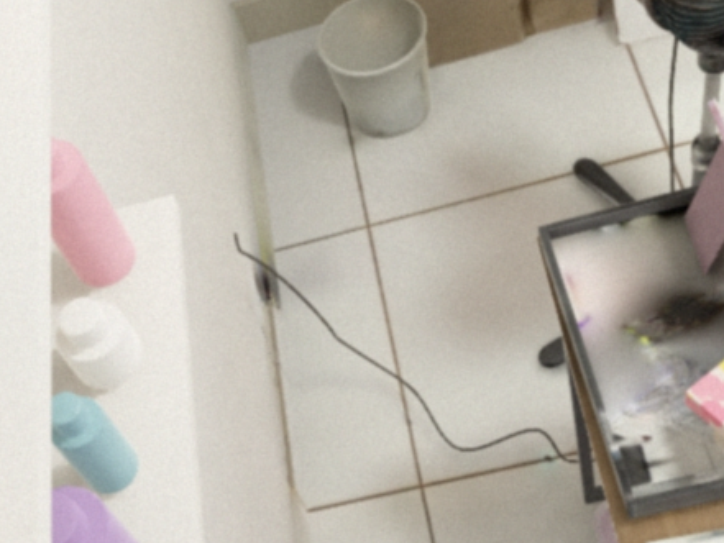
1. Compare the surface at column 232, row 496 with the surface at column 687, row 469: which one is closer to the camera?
surface at column 687, row 469
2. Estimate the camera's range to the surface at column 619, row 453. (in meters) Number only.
1.48
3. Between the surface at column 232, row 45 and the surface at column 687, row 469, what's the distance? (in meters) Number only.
1.72
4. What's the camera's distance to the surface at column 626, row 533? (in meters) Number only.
1.46
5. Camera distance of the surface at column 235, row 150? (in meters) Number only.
2.58
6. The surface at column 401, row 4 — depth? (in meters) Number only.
2.75
